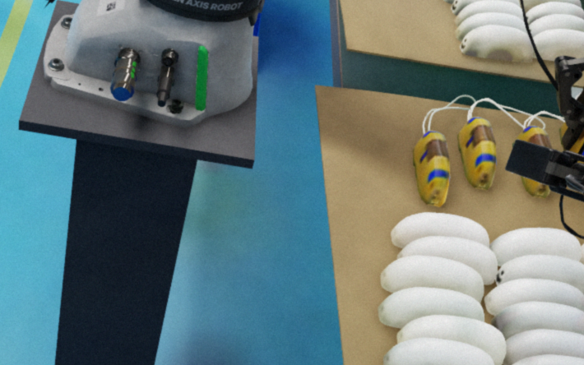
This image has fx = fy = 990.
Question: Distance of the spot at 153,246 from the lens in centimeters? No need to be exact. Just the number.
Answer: 114

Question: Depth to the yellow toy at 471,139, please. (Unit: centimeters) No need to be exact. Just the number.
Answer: 108

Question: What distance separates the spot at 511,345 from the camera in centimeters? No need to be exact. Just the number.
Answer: 87

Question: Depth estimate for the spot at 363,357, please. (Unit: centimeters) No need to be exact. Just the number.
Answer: 85

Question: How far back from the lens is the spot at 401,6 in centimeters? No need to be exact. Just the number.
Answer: 132

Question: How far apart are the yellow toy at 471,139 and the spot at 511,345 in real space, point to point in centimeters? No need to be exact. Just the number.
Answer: 28

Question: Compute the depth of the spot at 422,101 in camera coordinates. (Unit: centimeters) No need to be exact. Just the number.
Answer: 116

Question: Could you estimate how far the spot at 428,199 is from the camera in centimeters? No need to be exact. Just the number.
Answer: 102

